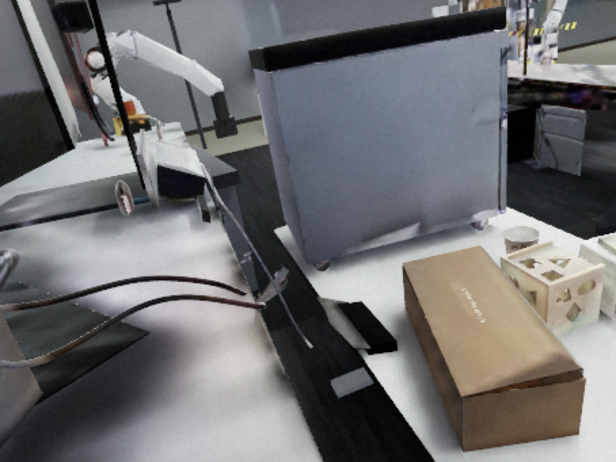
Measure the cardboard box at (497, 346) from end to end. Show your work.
Actual span ≈ 42.0 cm
Edges: (459, 250), (535, 441)
Span in the image = √((535 − 459)² + (441 − 250)²) = 206 px
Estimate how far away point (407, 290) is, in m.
1.032
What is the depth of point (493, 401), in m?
0.690
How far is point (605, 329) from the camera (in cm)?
93.3
